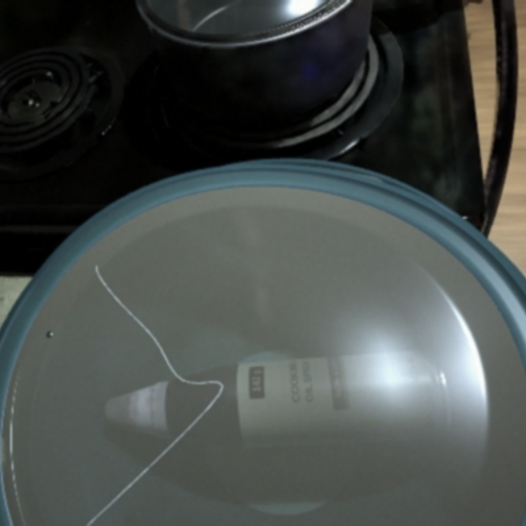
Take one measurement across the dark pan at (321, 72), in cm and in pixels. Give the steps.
Physical size: about 16.5 cm
Edge pixels: (163, 64), (362, 60)
Size in pixels = sqrt((362 - 163)^2 + (64 - 60)^2) = 199 px
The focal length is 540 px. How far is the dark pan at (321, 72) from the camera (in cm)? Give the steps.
Distance = focal length * physical size / size in pixels = 540 * 16.5 / 199 = 44.8 cm
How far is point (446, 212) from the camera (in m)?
0.301
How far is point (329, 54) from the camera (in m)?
0.414
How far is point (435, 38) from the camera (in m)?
0.483
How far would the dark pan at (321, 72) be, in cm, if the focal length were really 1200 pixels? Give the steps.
Distance = focal length * physical size / size in pixels = 1200 * 16.5 / 199 = 99.5 cm
